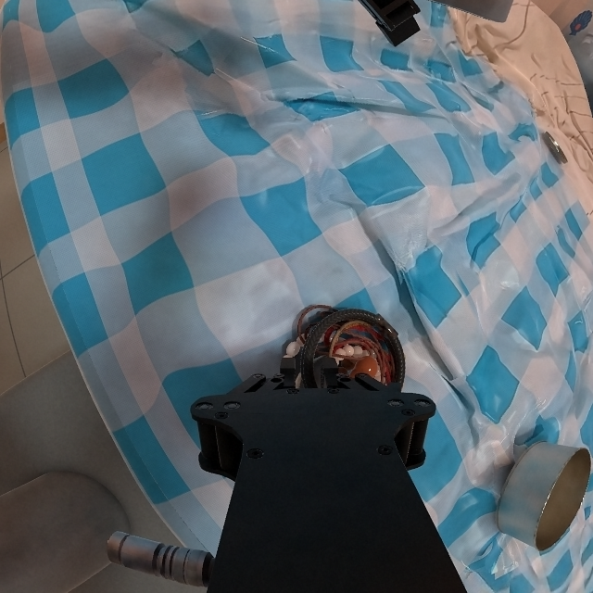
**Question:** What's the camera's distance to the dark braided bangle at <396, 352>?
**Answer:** Roughly 0.195 metres.

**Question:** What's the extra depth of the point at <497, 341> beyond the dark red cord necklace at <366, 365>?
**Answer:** Roughly 0.068 metres.

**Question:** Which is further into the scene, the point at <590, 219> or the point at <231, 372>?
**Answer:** The point at <590, 219>.

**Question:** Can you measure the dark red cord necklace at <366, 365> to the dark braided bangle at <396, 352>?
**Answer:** Roughly 0.031 metres.

